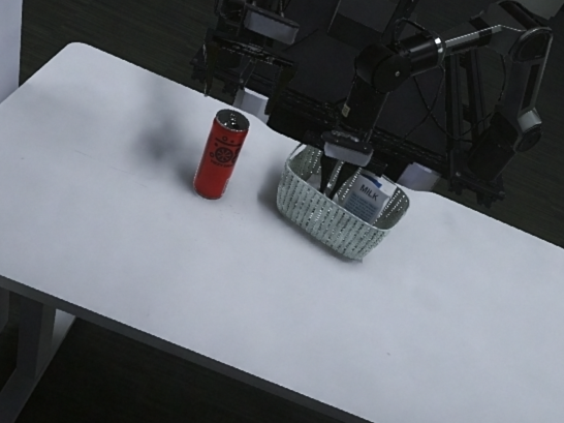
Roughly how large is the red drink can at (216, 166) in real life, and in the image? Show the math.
Physical size: about 15.1 cm
Edges: (206, 198), (235, 110)
Apparent size = sqrt((235 - 206)^2 + (198 - 110)^2) = 93 px
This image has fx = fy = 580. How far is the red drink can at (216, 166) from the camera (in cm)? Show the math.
Distance = focal length * physical size / apparent size = 580 * 15.1 / 93 = 94.2 cm
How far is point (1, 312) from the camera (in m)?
1.439
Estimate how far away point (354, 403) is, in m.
0.790
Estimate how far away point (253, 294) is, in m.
0.864
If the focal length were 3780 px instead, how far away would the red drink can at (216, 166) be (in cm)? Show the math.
Distance = focal length * physical size / apparent size = 3780 * 15.1 / 93 = 613.7 cm
